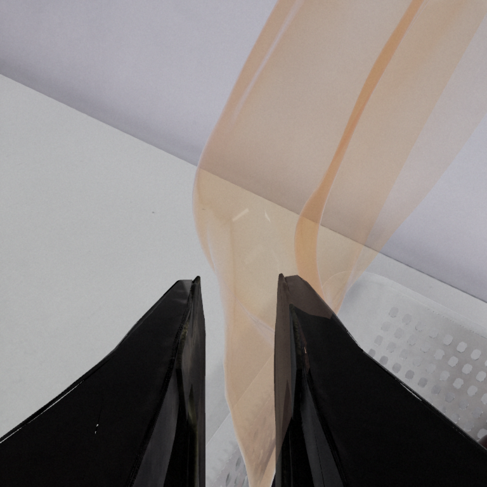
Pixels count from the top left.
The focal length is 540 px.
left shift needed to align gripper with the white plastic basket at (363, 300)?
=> No
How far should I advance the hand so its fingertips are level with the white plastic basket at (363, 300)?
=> Measured along the approach axis, the fingertips are short of the white plastic basket at (363, 300) by 25.7 cm.
